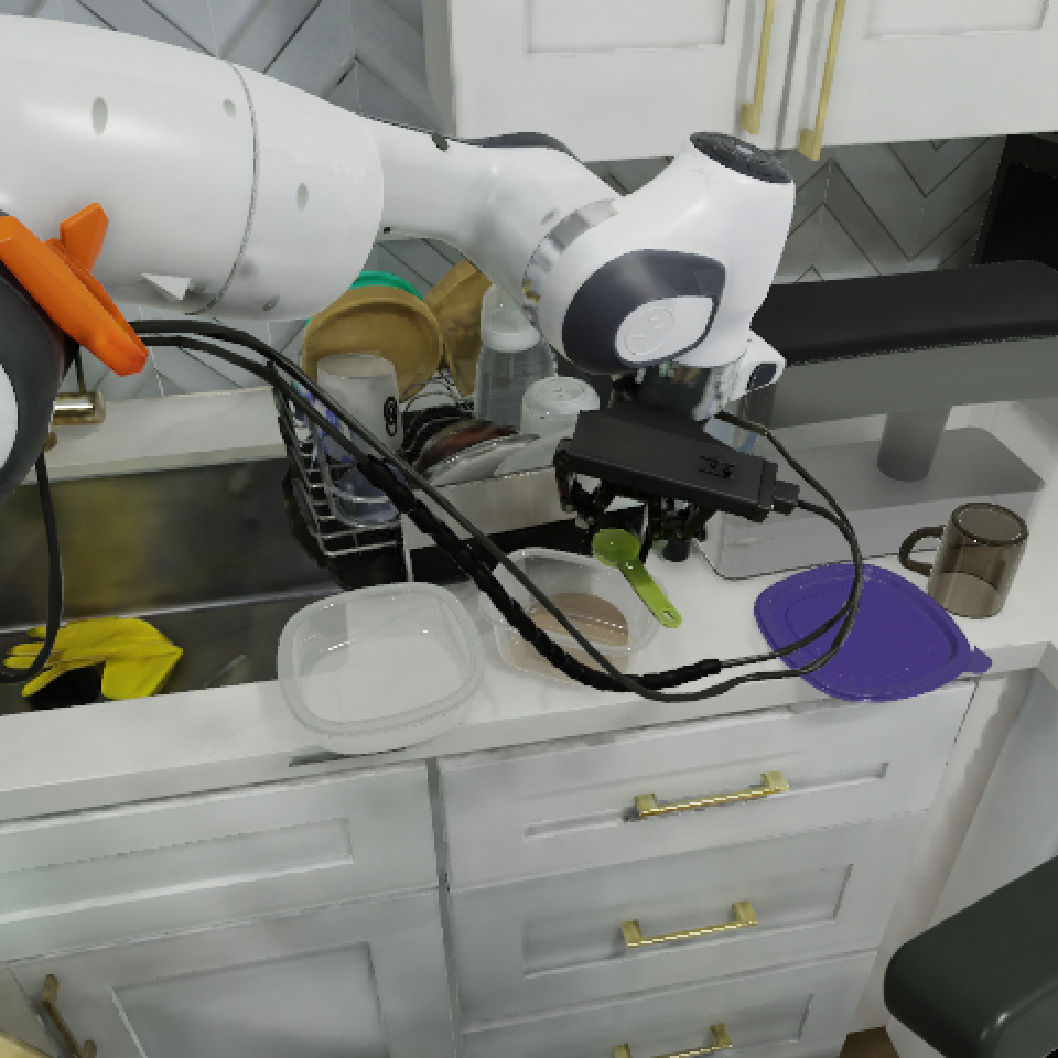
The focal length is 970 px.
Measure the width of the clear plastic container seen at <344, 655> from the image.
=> About 170 mm, judging by the image.
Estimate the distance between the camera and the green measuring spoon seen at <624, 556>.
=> The green measuring spoon seen at <624, 556> sits about 835 mm away.
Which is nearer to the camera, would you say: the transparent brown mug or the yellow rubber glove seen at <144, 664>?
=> The transparent brown mug, I think.
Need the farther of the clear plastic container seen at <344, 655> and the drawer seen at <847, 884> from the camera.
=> The drawer sits farther back.
